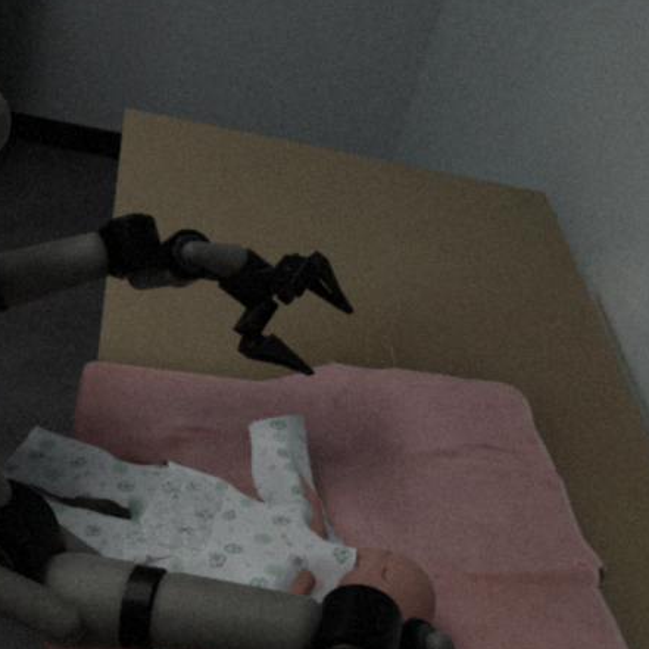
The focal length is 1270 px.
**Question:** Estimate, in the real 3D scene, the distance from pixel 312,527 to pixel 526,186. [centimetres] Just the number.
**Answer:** 136

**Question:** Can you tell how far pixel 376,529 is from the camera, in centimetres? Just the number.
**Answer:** 154

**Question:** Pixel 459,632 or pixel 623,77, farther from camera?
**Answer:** pixel 623,77

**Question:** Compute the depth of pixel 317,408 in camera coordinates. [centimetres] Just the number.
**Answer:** 170

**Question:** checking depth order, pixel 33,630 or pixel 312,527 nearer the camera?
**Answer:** pixel 33,630

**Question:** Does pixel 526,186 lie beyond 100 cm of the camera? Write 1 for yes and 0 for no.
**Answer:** 1

